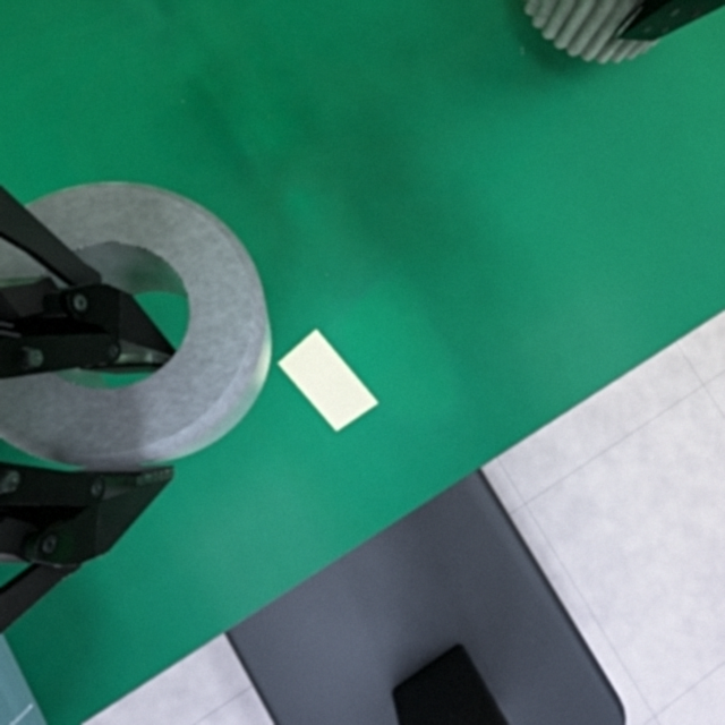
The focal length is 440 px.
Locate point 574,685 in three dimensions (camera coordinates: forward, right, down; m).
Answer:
(0.832, 0.401, 0.610)

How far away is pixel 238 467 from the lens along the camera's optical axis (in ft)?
0.909

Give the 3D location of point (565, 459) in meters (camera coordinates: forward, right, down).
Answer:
(1.153, 0.531, 0.253)

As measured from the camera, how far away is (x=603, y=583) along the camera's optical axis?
112.2 cm

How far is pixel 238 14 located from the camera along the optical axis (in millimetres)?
313

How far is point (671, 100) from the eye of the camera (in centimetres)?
33.1

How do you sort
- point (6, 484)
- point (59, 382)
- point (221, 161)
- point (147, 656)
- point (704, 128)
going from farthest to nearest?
1. point (704, 128)
2. point (221, 161)
3. point (147, 656)
4. point (59, 382)
5. point (6, 484)

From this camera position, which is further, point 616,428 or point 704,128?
point 616,428

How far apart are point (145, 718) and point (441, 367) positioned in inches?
47.83

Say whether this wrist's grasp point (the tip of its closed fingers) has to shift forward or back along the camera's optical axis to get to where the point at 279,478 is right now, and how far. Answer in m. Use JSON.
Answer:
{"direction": "forward", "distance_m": 0.113}

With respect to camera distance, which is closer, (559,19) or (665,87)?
(559,19)

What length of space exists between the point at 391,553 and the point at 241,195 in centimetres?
73.0

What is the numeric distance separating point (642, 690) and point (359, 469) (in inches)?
51.57

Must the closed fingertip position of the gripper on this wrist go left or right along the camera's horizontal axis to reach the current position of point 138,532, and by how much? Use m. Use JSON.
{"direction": "left", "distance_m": 0.055}

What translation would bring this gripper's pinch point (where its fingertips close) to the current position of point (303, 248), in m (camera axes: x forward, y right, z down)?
(0.132, 0.041, -0.098)

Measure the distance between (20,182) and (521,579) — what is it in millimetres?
937

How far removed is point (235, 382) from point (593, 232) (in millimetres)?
282

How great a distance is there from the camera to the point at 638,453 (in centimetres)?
116.9

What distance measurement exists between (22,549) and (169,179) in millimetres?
264

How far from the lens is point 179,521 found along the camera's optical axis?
0.271m

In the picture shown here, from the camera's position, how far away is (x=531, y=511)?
3.708ft

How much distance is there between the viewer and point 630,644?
1.110 metres

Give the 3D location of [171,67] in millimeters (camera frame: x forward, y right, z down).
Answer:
(305, -132, -204)

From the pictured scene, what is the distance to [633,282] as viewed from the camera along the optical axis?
311 mm

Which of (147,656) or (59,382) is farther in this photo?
(147,656)

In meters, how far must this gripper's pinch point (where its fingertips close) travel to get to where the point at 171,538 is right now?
0.140

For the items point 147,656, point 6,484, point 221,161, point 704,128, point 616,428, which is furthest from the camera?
point 616,428
